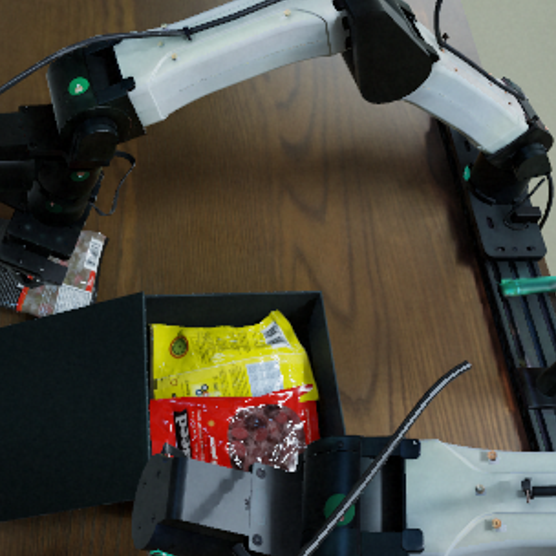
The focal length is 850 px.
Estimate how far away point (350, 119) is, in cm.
109.2
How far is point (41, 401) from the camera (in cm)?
83.4
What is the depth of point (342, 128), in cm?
108.3
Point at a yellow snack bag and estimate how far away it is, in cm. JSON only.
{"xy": [238, 372], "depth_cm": 84.3}
